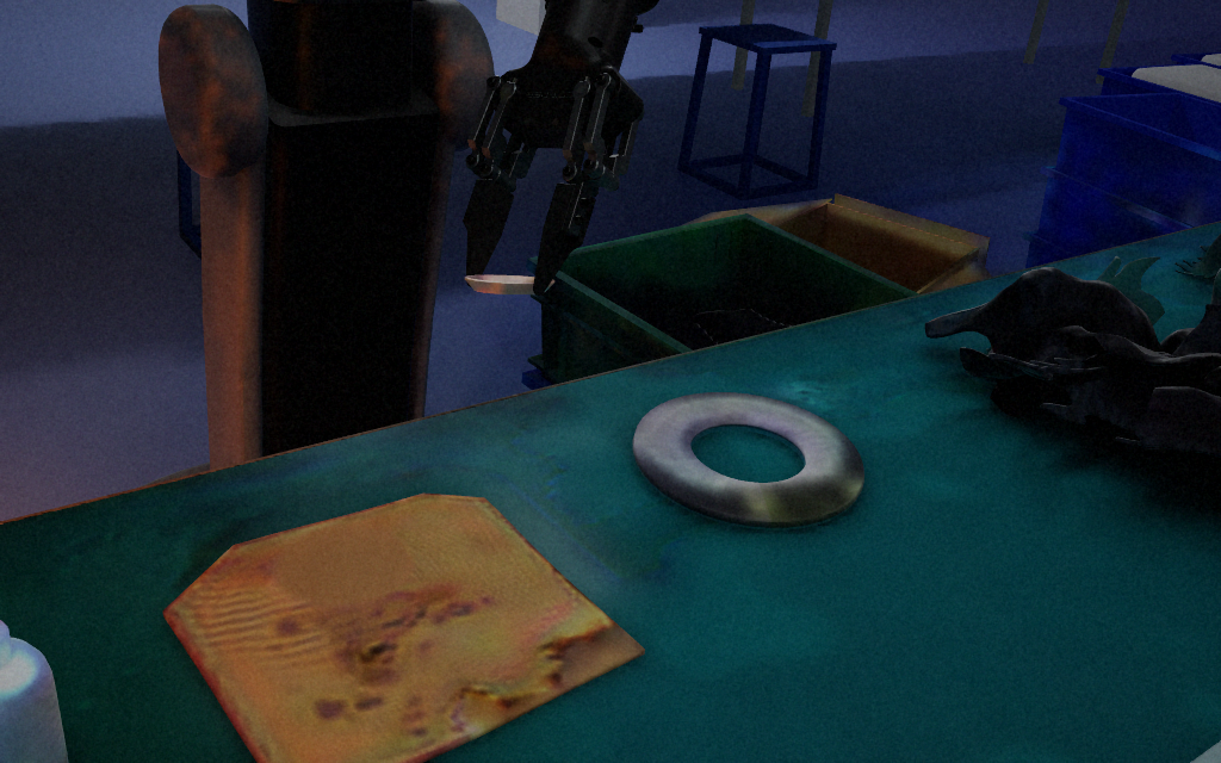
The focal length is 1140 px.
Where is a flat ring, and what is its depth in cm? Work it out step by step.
Pixel: (818, 452)
Opposite edges: (633, 440), (864, 482)
Span in the image = sqrt((864 - 633)**2 + (482 - 440)**2) = 235 px
Actual span ~ 13.2 cm
Depth = focal length * actual span / span in the image = 1140 * 13.2 / 235 = 64.0 cm
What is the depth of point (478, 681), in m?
0.478
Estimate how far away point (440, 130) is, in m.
1.053
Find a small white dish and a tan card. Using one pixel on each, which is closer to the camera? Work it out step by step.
Small white dish: at (510, 286), depth ~ 59.6 cm
Tan card: at (432, 665), depth ~ 48.4 cm
Compare the depths: 48.4 < 59.6
Answer: tan card
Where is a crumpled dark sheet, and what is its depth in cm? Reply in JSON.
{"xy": [1047, 353], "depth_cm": 72.6}
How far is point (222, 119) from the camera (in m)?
0.914
